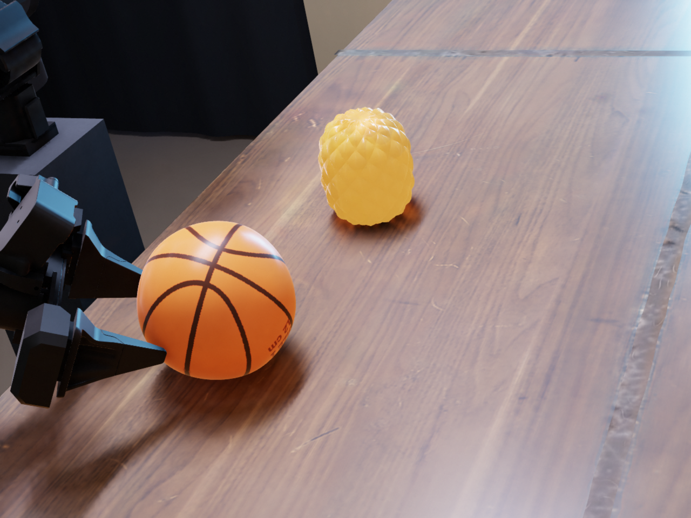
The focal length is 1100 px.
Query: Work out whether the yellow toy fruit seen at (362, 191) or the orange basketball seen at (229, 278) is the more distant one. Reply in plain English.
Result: Of the yellow toy fruit seen at (362, 191) and the orange basketball seen at (229, 278), the more remote from the camera is the yellow toy fruit.
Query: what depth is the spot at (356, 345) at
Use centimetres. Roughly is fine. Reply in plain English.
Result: The spot at (356, 345) is at a depth of 85 cm.
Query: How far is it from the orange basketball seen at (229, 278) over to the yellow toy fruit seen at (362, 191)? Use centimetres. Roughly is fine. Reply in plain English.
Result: The distance of the orange basketball seen at (229, 278) from the yellow toy fruit seen at (362, 191) is about 23 cm.
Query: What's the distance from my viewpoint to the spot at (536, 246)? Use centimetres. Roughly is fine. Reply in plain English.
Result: The distance from the camera to the spot at (536, 246) is 92 cm.
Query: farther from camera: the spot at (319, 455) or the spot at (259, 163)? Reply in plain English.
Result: Ranking the spot at (319, 455) and the spot at (259, 163) by depth, the farther comes out as the spot at (259, 163).
